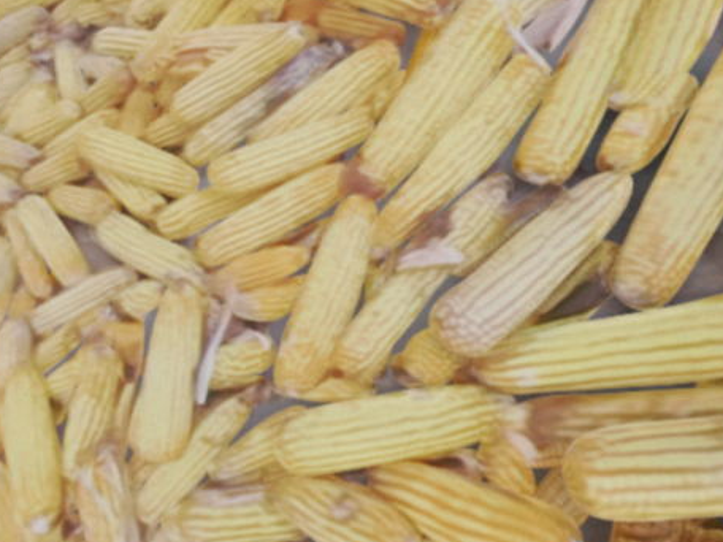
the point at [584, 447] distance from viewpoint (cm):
35.8
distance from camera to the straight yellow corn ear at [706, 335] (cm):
37.6
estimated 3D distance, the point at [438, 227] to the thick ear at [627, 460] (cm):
21.6
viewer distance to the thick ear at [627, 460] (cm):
34.2
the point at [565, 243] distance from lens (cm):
42.7
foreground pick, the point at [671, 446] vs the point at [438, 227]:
point at [671, 446]
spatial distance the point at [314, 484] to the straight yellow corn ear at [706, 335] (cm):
29.0
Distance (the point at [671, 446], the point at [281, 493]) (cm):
27.5
